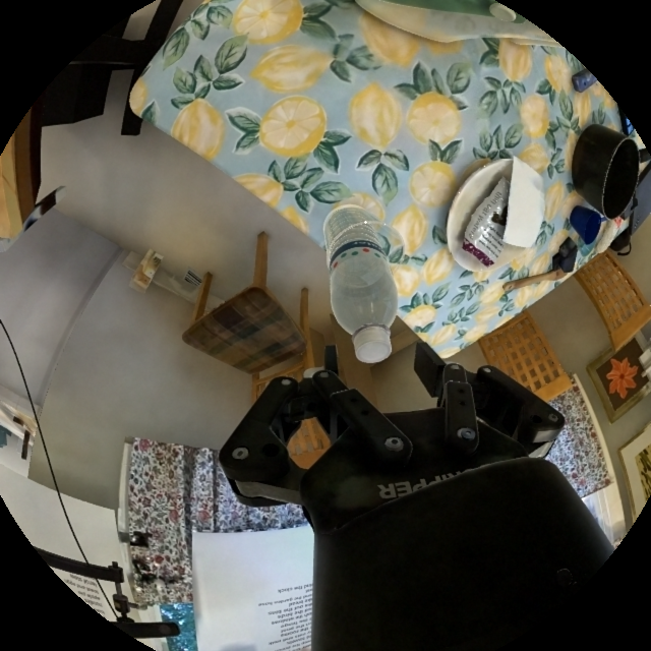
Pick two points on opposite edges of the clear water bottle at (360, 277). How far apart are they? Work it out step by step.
Actual size ~ 6.0 cm
Edges: (329, 284), (392, 272)
Size in the image = sqrt((392 - 329)**2 + (284 - 272)**2) = 64 px
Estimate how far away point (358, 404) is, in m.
0.092
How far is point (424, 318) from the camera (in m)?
0.536
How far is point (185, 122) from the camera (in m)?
0.196
